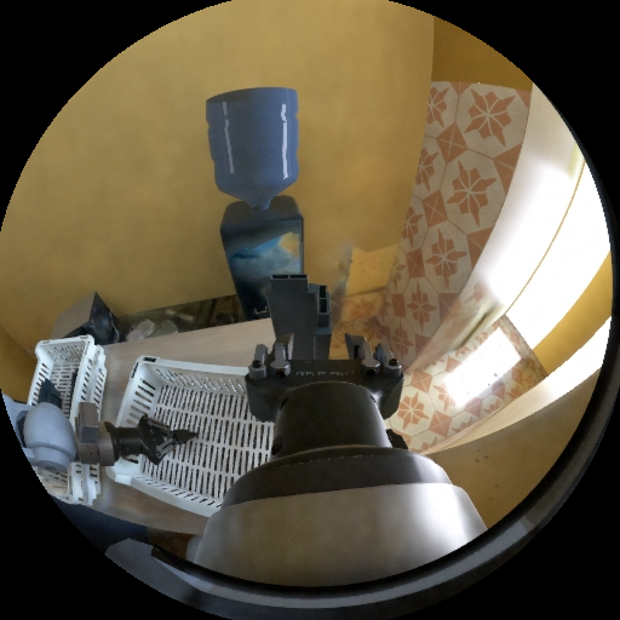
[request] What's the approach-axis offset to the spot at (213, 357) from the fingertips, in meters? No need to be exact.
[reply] About 0.24m, forward only.
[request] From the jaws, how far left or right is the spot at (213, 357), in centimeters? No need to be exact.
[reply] It comes to 25cm left.
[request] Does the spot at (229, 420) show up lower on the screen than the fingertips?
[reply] Yes.
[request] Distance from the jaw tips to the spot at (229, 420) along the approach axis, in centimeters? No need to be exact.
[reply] The spot at (229, 420): 11cm.
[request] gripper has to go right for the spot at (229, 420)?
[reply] no
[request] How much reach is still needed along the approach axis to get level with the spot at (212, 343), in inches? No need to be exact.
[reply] About 11in.
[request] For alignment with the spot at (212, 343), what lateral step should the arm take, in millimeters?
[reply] 262mm left or so.
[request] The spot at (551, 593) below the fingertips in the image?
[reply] Yes.
